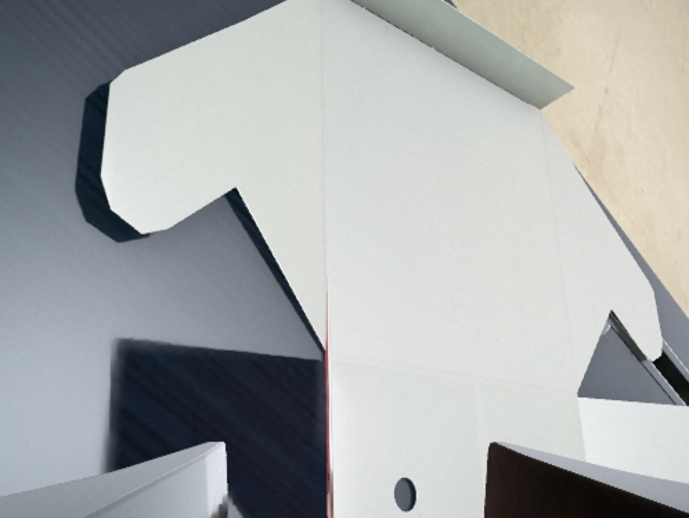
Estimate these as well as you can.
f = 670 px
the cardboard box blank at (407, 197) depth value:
25cm.
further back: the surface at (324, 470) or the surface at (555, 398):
The surface at (555, 398).
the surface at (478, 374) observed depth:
25cm.
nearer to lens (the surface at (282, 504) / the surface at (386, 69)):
The surface at (282, 504).
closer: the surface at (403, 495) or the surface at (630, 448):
The surface at (403, 495).
